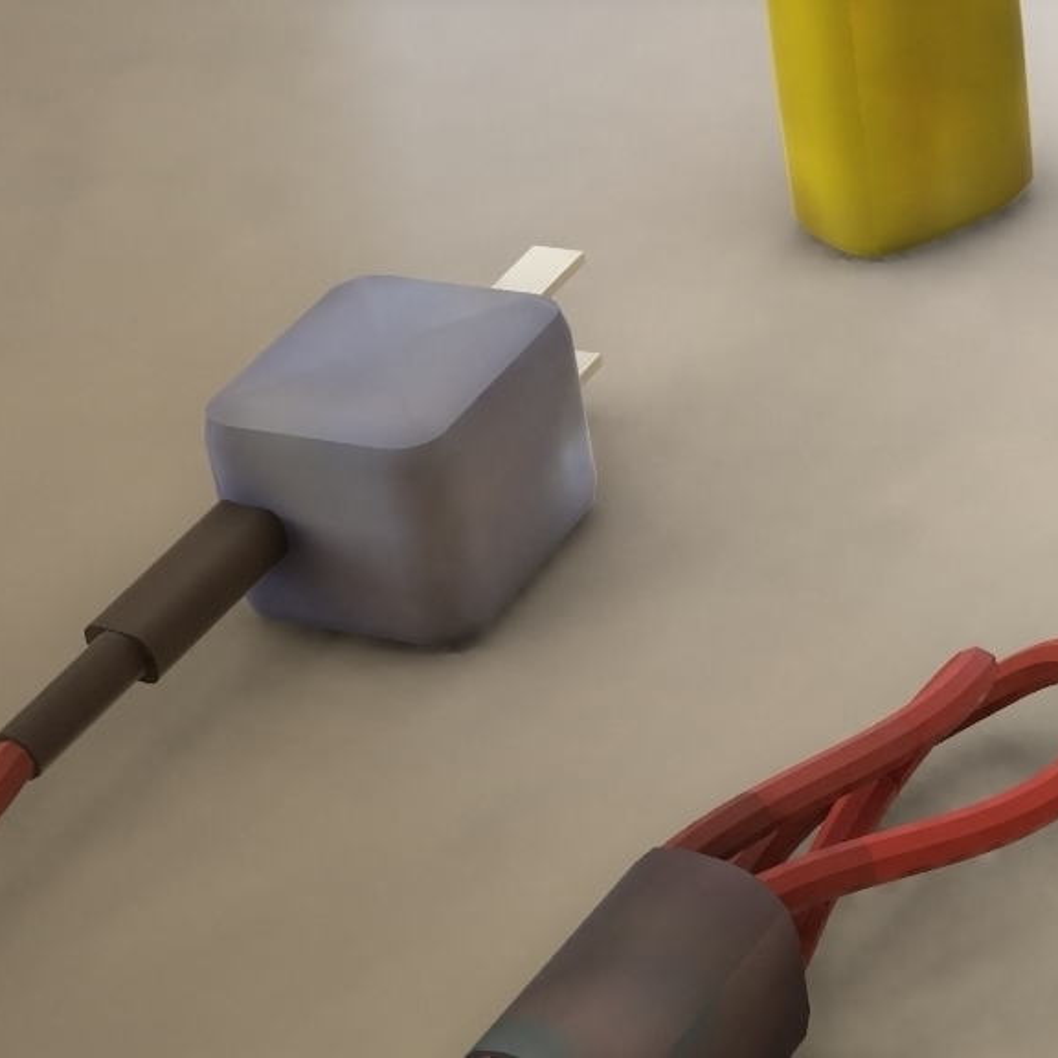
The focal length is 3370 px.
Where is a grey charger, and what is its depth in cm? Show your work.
Pixel: (439, 478)
Edges: (217, 492), (587, 428)
Size in pixels = √((587 − 217)² + (492 − 428)²) = 375 px
Actual size ≈ 3.9 cm
Distance = focal length × actual size ÷ size in pixels = 3370 × 3.9 ÷ 375 = 35.0 cm
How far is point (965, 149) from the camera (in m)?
0.396
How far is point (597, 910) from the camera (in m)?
0.269
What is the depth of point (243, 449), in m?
0.331
